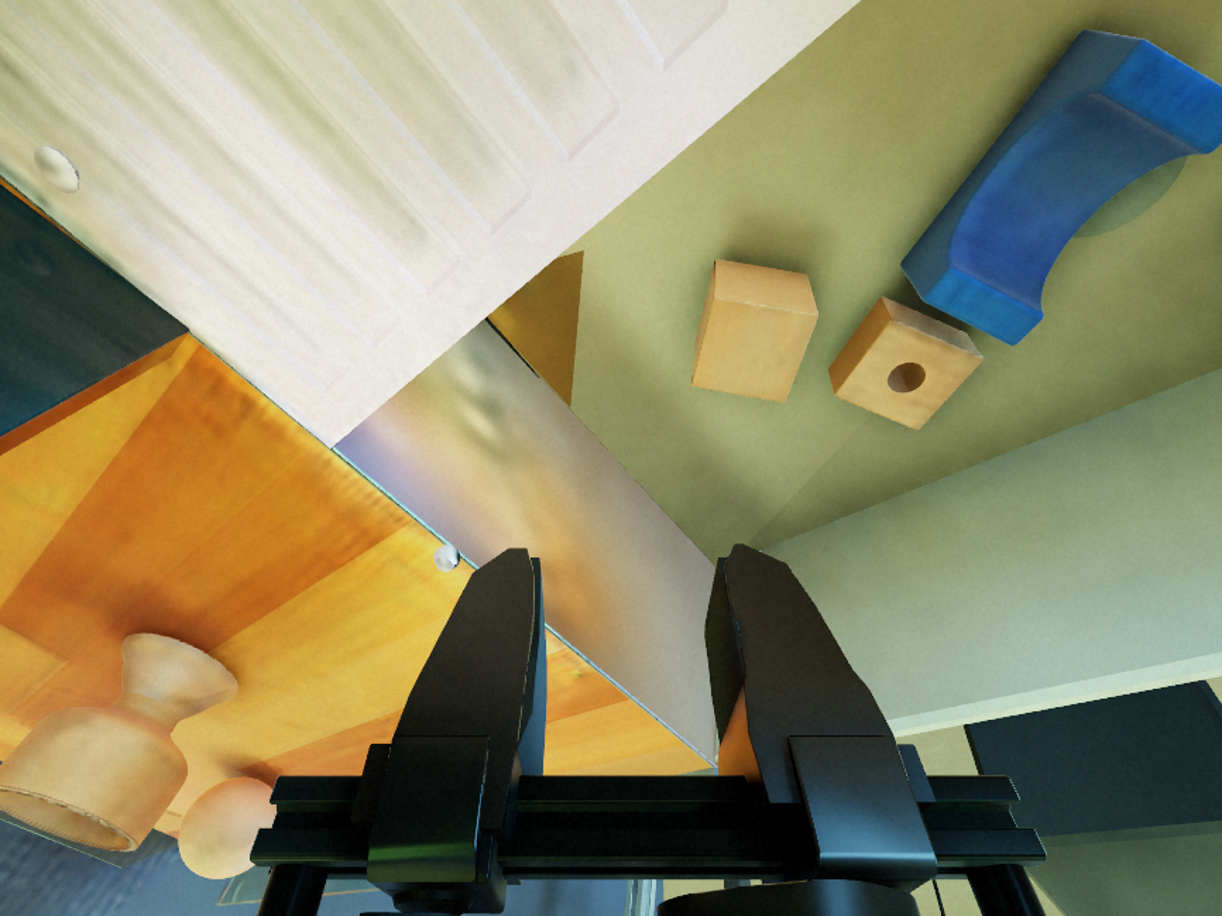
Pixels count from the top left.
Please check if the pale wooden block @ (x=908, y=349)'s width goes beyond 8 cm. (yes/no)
No.

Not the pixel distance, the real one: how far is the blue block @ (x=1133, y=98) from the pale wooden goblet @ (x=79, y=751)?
31.7 cm

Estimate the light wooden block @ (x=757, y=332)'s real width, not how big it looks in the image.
It's about 3.4 cm across.

